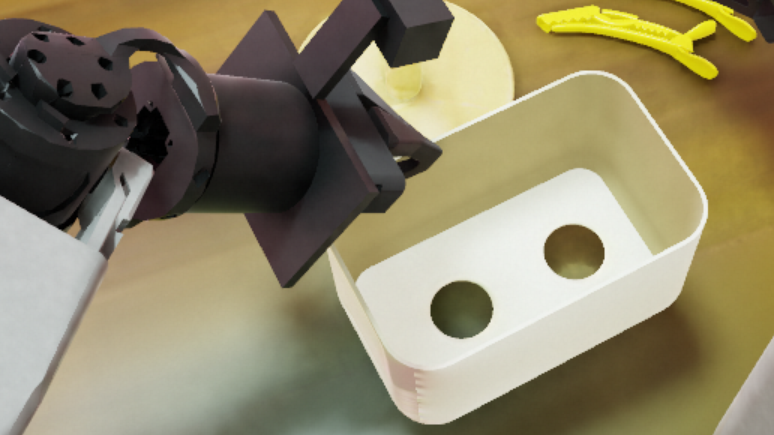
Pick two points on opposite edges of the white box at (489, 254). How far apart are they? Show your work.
Actual span ≈ 17.7 cm
Edges: (354, 326), (679, 155)
Apparent span = √((679 - 354)² + (326 - 155)²) = 367 px
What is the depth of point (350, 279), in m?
0.583
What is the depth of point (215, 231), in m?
0.722
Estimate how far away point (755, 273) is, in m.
0.723
